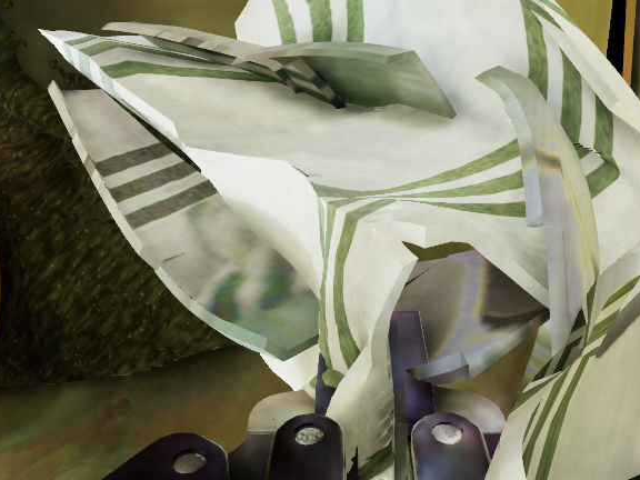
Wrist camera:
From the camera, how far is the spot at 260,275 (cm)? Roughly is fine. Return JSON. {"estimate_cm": 18}
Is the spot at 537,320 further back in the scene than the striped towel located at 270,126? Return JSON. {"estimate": false}
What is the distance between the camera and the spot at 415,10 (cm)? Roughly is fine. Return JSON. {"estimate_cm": 19}
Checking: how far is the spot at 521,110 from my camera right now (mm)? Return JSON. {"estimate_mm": 141}
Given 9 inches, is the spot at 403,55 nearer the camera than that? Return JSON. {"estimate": true}
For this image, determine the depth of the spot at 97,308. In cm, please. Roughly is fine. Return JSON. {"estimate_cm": 60}
